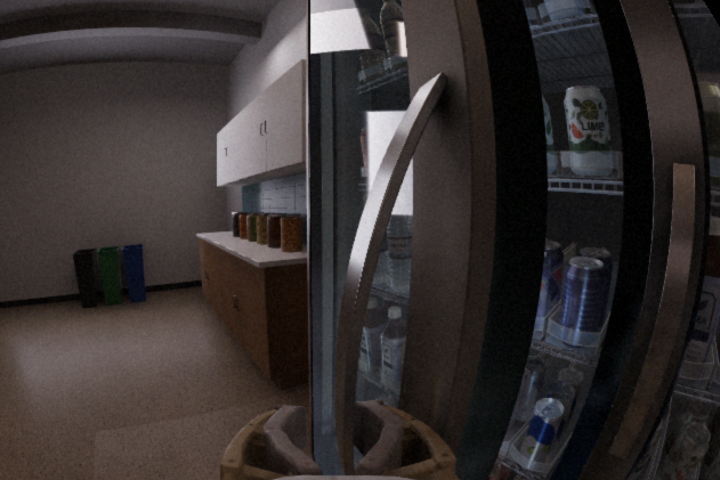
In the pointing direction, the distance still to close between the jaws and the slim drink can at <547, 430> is nineteen centimetres.
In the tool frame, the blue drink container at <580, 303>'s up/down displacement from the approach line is four centimetres up.
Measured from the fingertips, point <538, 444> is forty-four centimetres away.
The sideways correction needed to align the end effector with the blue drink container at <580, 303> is thirty-five centimetres to the right.
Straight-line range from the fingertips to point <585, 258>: forty-three centimetres.
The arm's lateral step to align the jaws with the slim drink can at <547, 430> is thirty-five centimetres to the right.
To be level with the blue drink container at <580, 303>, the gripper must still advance fifteen centimetres.
